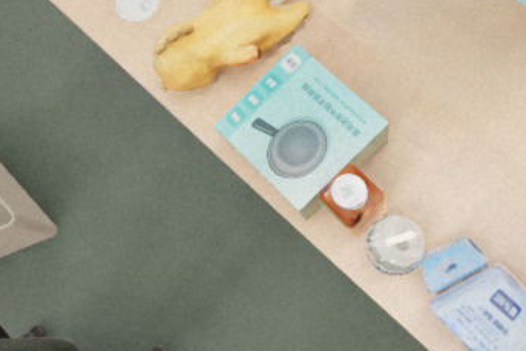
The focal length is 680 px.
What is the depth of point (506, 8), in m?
0.884
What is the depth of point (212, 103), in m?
0.975
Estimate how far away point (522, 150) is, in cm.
83.4
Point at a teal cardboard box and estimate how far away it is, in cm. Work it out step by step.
Location: (284, 123)
Endpoints: (260, 174), (347, 87)
Size in the image = sqrt((347 - 260)^2 + (174 - 87)^2) = 123 px
Actual size ≈ 15.0 cm
Distance = focal length * actual size / size in the image = 680 * 15.0 / 123 = 82.9 cm
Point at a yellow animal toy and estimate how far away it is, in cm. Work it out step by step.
Location: (206, 52)
Endpoints: (155, 71), (283, 2)
Size in the image = sqrt((283 - 155)^2 + (71 - 2)^2) = 145 px
Actual size ≈ 19.6 cm
Distance = focal length * actual size / size in the image = 680 * 19.6 / 145 = 91.9 cm
